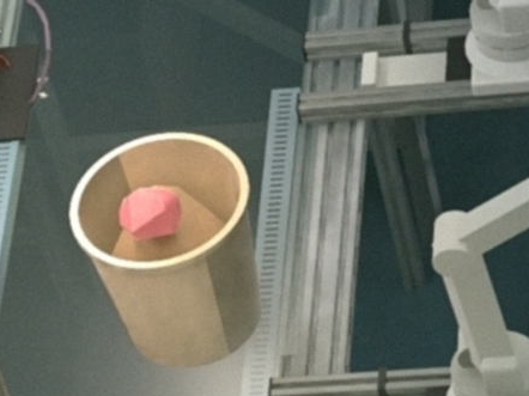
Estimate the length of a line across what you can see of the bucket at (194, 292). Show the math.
Real size ≈ 29.5 cm
Opposite edges: (129, 142), (234, 351)
Size in pixels = √((234 − 129)² + (351 − 142)²) = 234 px
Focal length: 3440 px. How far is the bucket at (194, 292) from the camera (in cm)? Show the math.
Distance = focal length × real size ÷ size in pixels = 3440 × 29.5 ÷ 234 = 433.7 cm
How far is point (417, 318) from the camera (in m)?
5.35
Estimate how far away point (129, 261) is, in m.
4.20
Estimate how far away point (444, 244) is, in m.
3.98
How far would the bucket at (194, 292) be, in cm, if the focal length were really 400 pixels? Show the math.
Distance = focal length × real size ÷ size in pixels = 400 × 29.5 ÷ 234 = 50.4 cm
